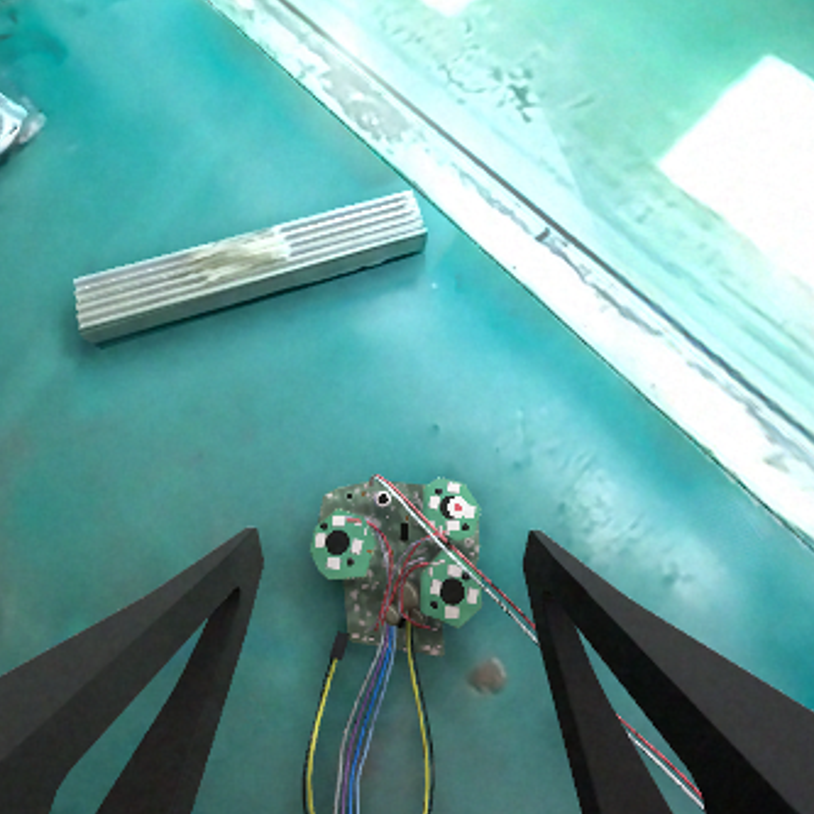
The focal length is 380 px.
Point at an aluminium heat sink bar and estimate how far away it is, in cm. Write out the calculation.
Location: (385, 226)
Edges: (78, 317), (422, 223)
Span in the image = √((422 - 78)² + (317 - 223)²) = 357 px
Physical span ≈ 14.0 cm
Depth = focal length × physical span / span in the image = 380 × 14.0 / 357 = 14.9 cm
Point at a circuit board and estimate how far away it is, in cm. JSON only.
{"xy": [402, 590], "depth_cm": 12.0}
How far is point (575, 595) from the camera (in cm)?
7.7
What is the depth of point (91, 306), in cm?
14.5
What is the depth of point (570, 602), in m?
0.079
